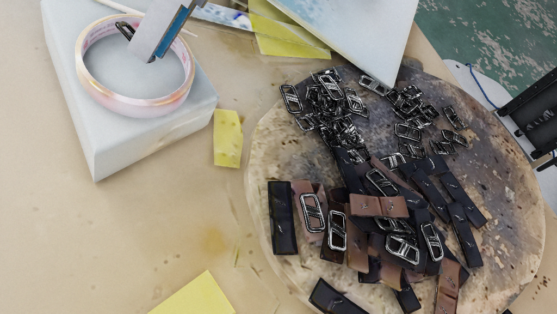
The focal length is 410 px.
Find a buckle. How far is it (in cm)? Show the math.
Position in the image: (390, 92)
Edge pixels: (389, 90), (412, 111)
Size in pixels = sqrt((412 - 389)^2 + (111 - 90)^2) = 31 px
Actual size ≈ 3.5 cm
Distance = focal length * actual size / size in pixels = 410 * 3.5 / 31 = 46.3 cm
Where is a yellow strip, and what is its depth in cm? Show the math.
Position in the image: (224, 146)
Edge pixels: (213, 138), (243, 138)
Size in pixels = 243 - 213 = 30 px
Actual size ≈ 2.9 cm
Distance = focal length * actual size / size in pixels = 410 * 2.9 / 30 = 39.6 cm
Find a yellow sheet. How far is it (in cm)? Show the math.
Position in the image: (270, 44)
Edge pixels: (257, 43), (321, 58)
Size in pixels = sqrt((321 - 257)^2 + (58 - 43)^2) = 66 px
Actual size ≈ 7.8 cm
Distance = focal length * actual size / size in pixels = 410 * 7.8 / 66 = 48.5 cm
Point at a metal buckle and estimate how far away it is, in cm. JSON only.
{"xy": [119, 25], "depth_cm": 28.7}
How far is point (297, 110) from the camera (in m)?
0.402
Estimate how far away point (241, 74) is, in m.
0.425
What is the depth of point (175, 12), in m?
0.270
